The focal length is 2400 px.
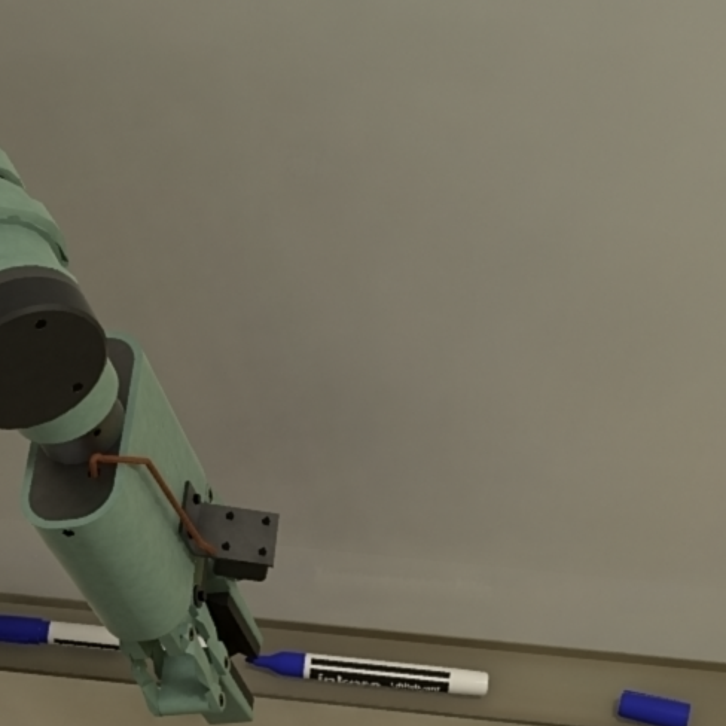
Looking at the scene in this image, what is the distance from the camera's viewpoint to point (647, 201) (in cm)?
110.1

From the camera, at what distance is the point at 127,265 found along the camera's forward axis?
3.748 ft

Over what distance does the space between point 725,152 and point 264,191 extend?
21.1cm

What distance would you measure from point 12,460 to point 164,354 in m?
0.109

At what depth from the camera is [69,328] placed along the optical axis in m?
0.818

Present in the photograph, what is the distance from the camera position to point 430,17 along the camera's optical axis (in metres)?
1.050

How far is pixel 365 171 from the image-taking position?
110.1 cm

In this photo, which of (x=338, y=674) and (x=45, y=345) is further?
(x=338, y=674)

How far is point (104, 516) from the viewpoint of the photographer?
3.142 feet

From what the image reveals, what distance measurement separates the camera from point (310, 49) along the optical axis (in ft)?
3.489

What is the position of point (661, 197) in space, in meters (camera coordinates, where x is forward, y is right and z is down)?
(1.099, 0.136, -0.076)

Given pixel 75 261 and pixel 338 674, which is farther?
pixel 338 674

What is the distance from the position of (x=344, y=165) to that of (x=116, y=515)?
0.223m

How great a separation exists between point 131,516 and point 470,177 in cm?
24.1

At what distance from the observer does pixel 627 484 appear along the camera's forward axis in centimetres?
120.5

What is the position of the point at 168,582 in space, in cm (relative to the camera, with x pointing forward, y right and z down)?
(101.0, -8.2, 9.3)

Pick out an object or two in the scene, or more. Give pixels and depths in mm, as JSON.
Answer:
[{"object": "blue-capped marker", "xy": [97, 637], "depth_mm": 1254}, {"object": "blue marker cap", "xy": [668, 717], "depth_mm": 1235}]

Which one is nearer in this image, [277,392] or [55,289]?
[55,289]
